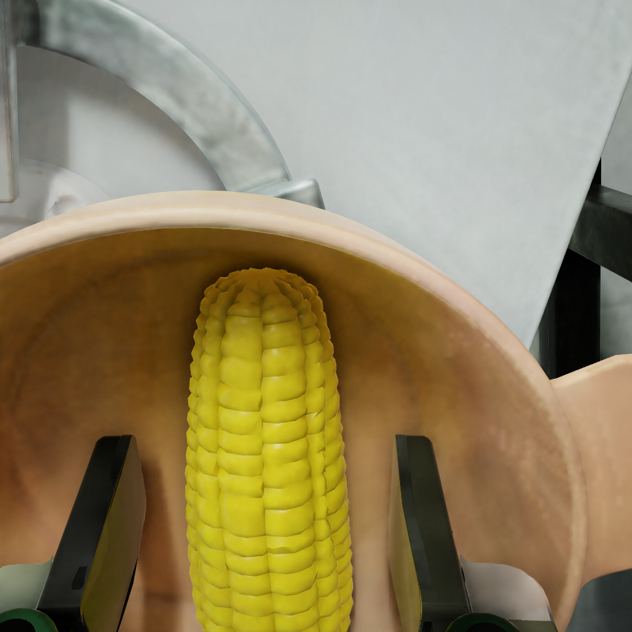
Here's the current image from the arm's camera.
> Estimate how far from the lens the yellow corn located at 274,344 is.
122 mm
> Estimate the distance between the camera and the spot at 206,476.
130 mm
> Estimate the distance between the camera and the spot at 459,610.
106 mm
